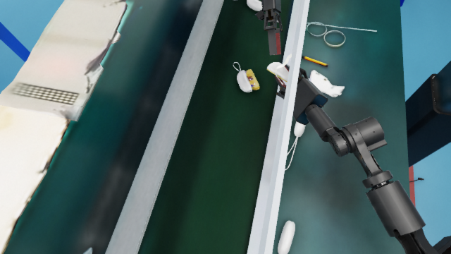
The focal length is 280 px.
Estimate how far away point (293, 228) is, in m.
0.76
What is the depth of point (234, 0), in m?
1.25
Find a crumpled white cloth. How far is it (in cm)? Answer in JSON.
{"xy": [317, 79], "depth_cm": 100.3}
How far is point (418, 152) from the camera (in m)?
1.12
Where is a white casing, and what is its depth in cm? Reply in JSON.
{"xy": [284, 248], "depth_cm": 73.4}
